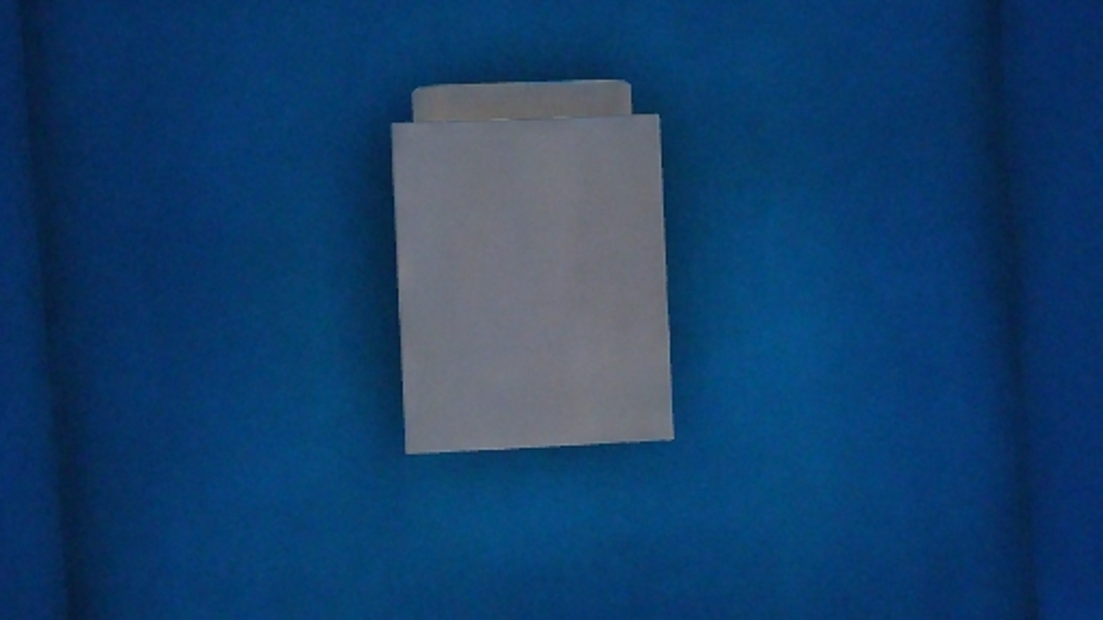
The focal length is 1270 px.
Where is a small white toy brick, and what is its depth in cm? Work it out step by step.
Location: (513, 186)
Endpoints: (523, 81), (539, 447)
Size in the image = √((539 − 523)² + (447 − 81)²) = 366 px
True size ≈ 4.3 cm
Depth = focal length × true size / size in the image = 1270 × 4.3 / 366 = 14.9 cm
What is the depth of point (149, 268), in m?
0.160
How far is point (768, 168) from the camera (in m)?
0.166
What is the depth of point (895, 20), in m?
0.167
